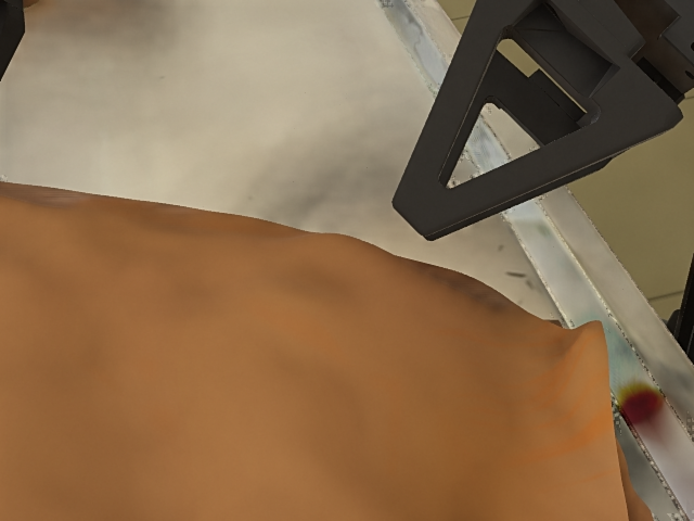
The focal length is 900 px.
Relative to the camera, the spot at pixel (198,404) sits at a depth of 235 mm.
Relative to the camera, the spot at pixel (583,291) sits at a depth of 399 mm.
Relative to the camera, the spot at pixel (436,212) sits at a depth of 264 mm.
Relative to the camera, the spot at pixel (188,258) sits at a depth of 286 mm.
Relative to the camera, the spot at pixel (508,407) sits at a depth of 254 mm.
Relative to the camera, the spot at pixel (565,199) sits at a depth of 442 mm.
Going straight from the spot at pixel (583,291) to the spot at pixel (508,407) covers 159 mm.
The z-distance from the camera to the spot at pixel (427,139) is 261 mm.
